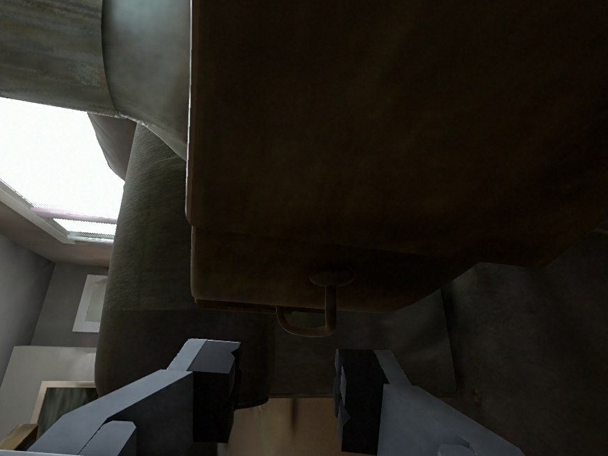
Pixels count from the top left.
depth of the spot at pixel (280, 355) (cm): 54.8
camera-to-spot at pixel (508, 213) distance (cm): 7.9
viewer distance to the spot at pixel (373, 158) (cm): 6.2
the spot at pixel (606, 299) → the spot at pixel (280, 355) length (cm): 48.2
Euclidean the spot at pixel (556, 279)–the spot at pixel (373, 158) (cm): 58.7
